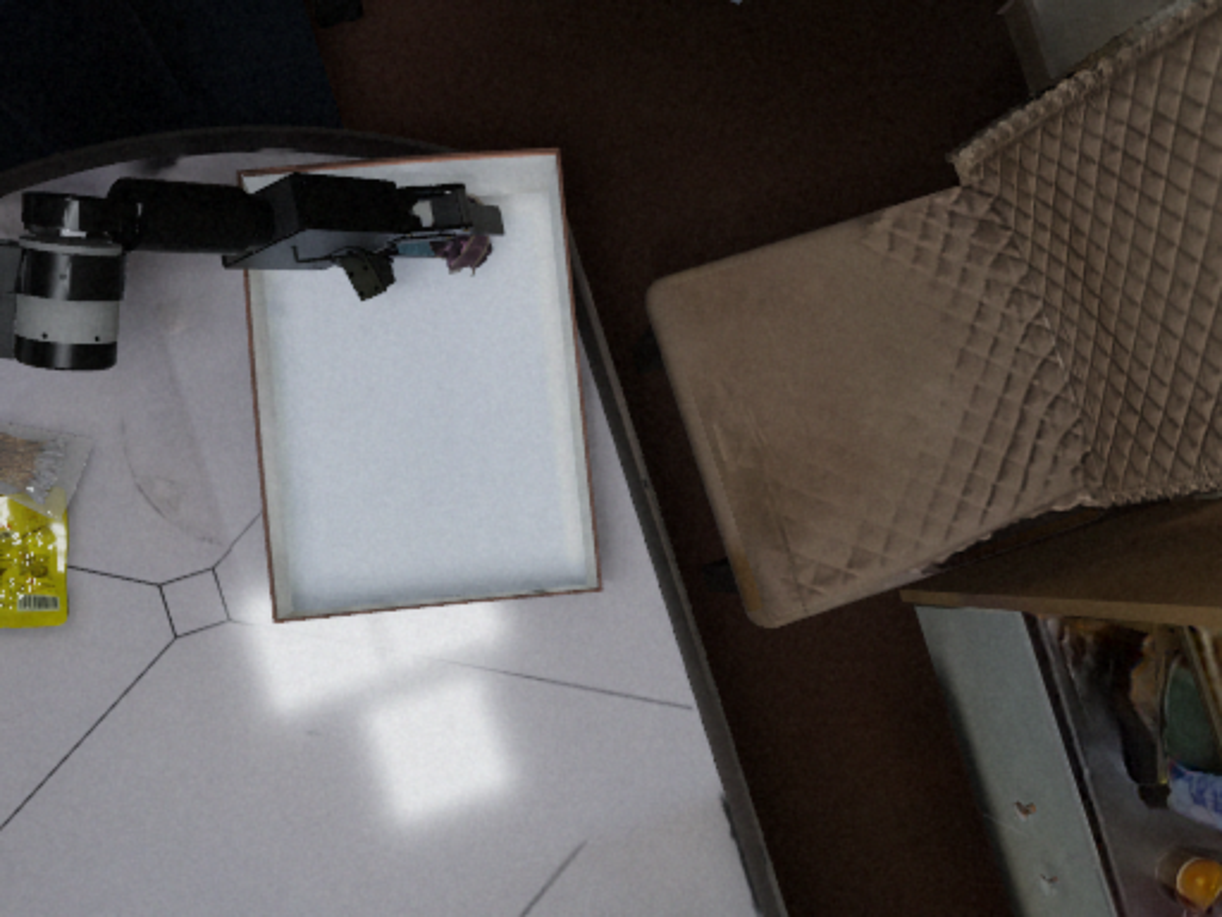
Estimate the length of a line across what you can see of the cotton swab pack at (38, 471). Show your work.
Real size ~ 6.2 cm
Endpoints: (32, 508), (46, 432)
Size in the image = sqrt((46 - 32)**2 + (508 - 432)**2) = 77 px
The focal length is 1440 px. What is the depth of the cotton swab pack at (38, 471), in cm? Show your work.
Distance from the camera = focal length * real size / size in the image = 1440 * 6.2 / 77 = 115.9 cm
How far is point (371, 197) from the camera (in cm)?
101.1
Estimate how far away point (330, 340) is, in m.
1.195
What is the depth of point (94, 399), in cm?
117.5
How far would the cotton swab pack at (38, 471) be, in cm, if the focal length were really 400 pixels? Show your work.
Distance from the camera = focal length * real size / size in the image = 400 * 6.2 / 77 = 32.2 cm
